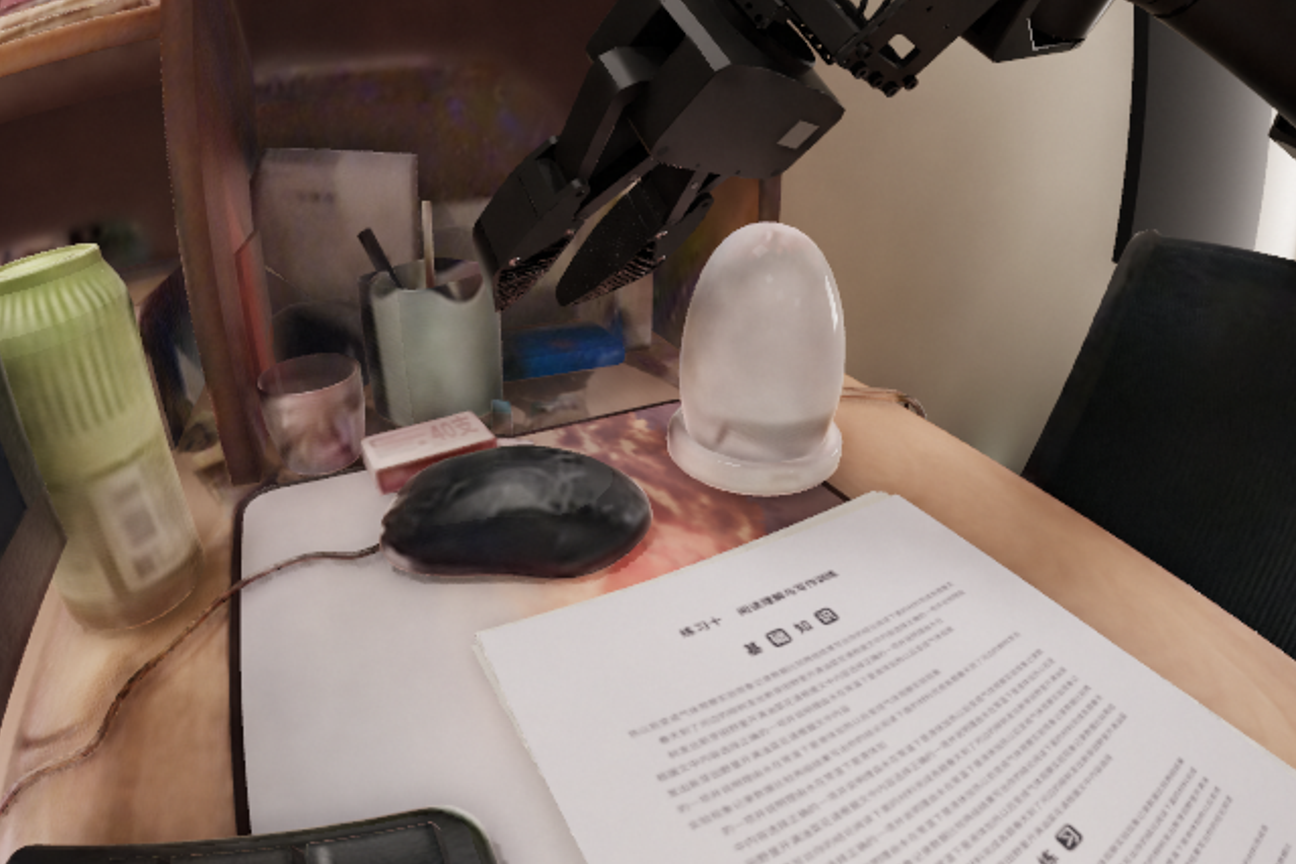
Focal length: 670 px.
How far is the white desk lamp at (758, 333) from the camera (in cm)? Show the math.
Real size ≈ 13.4 cm
Edge pixels: (752, 494), (763, 223)
Size in the image = √((763 − 752)² + (494 − 223)²) = 271 px
Depth = focal length × real size / size in the image = 670 × 13.4 / 271 = 33.1 cm
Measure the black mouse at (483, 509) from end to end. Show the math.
Real size ≈ 11.8 cm
Edge pixels: (389, 506), (652, 515)
Size in the image = √((652 − 389)² + (515 − 506)²) = 263 px
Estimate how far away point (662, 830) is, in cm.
15.5
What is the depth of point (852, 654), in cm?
21.4
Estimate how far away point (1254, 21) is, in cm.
14.0
